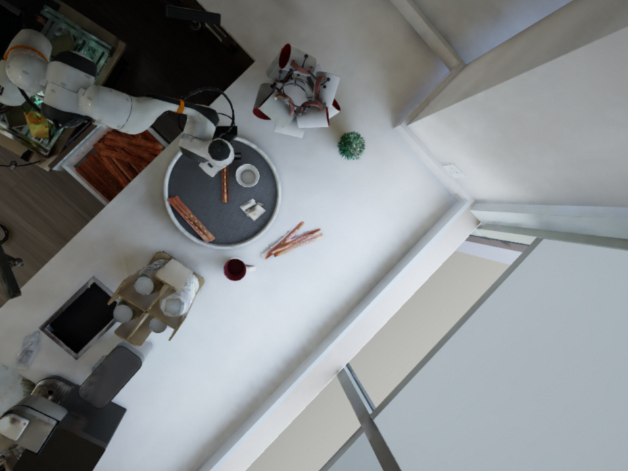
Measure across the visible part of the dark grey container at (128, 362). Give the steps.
True size: about 13.6 cm
Opposite edges: (101, 357), (128, 381)
Size in the image = sqrt((128 - 101)^2 + (381 - 357)^2) = 36 px
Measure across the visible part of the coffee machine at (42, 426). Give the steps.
True size: about 33.5 cm
Opposite edges: (8, 409), (102, 455)
Size in the image = sqrt((102 - 8)^2 + (455 - 409)^2) = 105 px
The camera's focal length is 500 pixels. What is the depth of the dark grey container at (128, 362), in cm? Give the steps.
Depth = focal length * true size / size in the image = 500 * 13.6 / 36 = 188.9 cm
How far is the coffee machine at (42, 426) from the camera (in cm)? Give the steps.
Depth = focal length * true size / size in the image = 500 * 33.5 / 105 = 159.5 cm
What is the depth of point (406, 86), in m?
2.13
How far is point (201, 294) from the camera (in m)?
2.05
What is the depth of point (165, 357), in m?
2.05
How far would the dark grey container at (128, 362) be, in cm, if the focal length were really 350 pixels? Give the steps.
Depth = focal length * true size / size in the image = 350 * 13.6 / 36 = 132.2 cm
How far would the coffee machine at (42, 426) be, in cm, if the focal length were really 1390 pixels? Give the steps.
Depth = focal length * true size / size in the image = 1390 * 33.5 / 105 = 443.5 cm
